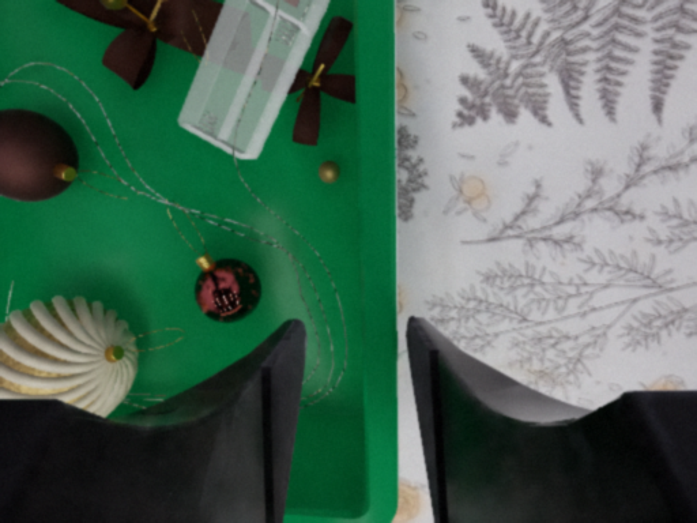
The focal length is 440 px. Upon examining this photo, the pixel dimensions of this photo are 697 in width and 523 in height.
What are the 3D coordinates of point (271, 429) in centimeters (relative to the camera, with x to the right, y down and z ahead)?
(-1.8, 3.9, 10.2)

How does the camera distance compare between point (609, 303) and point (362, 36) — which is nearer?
point (362, 36)

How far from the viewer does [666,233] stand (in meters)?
0.19

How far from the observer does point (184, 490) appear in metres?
0.06

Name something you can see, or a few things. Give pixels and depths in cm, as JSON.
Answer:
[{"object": "shiny dark red ball ornament", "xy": [229, 296], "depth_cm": 18.7}]

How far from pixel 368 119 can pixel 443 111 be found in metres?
0.07

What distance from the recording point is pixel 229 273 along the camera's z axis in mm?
190

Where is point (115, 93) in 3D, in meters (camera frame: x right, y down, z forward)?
(-0.108, -0.078, 0.202)

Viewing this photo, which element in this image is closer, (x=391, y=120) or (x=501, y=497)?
(x=501, y=497)

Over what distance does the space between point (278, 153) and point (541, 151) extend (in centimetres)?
11.6

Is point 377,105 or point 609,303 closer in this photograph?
point 377,105

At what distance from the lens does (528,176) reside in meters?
0.19

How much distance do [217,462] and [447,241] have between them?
0.500ft

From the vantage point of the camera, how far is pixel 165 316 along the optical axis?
0.23 metres

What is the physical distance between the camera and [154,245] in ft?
0.71

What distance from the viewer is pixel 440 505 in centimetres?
10.8

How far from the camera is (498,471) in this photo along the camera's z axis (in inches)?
2.64

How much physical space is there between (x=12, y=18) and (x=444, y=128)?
0.20 meters
